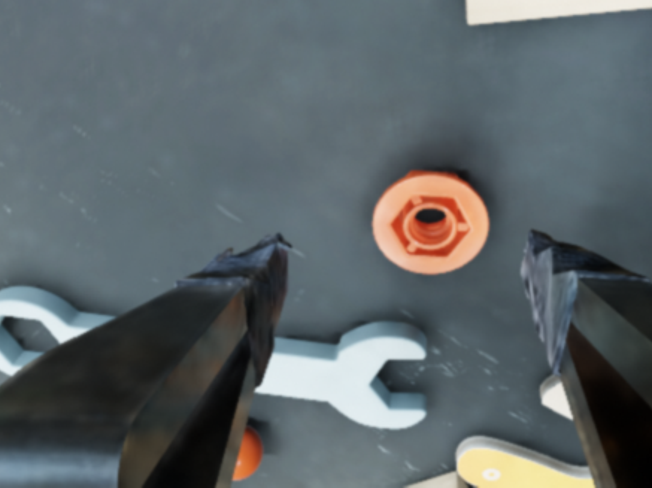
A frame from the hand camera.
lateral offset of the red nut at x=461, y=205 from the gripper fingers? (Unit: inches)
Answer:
Right by 0.7 in
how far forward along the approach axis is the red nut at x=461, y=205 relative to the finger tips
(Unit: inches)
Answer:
About 1.7 in
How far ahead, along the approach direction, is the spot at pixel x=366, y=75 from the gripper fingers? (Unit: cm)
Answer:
About 6.0 cm
